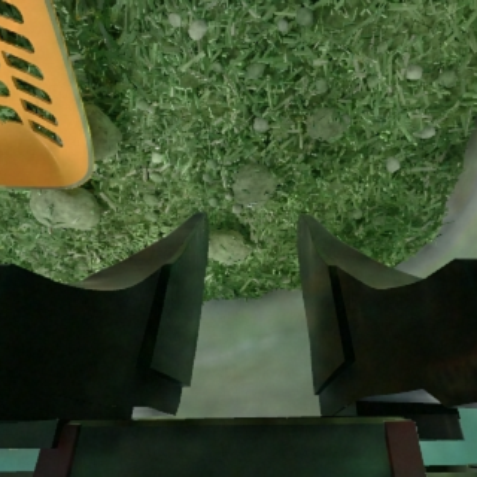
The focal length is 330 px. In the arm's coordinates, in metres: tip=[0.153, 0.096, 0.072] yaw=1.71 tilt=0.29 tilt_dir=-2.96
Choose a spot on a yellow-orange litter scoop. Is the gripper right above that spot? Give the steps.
Yellow-orange litter scoop: pixel (51, 169)
Where the gripper would land: (253, 189)
Error right in the picture ≈ -0.083 m
Error up in the picture ≈ 0.016 m
Picture right, in the arm's axes = (cos(yaw), sin(yaw)) = (cos(1.71), sin(1.71)) = (-0.139, 0.990)
Picture up, in the arm's axes = (-sin(yaw), cos(yaw)) = (-0.990, -0.139)
Move = error right * picture right + error up * picture up = -0.083 * (-0.139, 0.990) + 0.016 * (-0.990, -0.139) = (-0.004, -0.084) m
Goal = tip + move = (0.153, 0.096) + (-0.004, -0.084) = (0.149, 0.012) m
Distance to move = sqrt((-0.004)^2 + (-0.084)^2) = 0.084 m
Lined up (within 0.02 m)? 0.084 >= 0.02, so no
